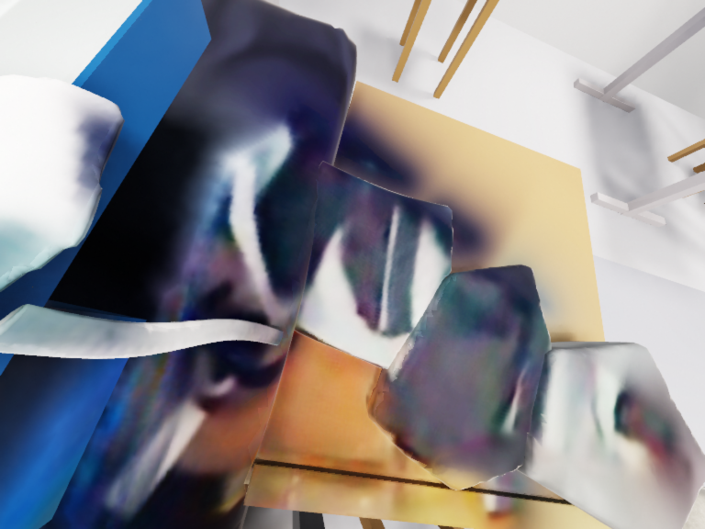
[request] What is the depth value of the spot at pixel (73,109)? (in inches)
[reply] 2.4
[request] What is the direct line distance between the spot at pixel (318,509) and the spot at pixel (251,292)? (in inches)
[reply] 8.0
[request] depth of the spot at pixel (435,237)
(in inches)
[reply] 10.4
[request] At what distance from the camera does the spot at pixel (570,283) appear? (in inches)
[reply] 14.8
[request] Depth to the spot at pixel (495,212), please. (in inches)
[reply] 15.0
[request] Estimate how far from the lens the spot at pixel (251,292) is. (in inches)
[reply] 7.6
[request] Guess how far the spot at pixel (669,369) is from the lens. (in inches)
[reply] 40.4
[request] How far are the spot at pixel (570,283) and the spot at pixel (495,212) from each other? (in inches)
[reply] 6.2
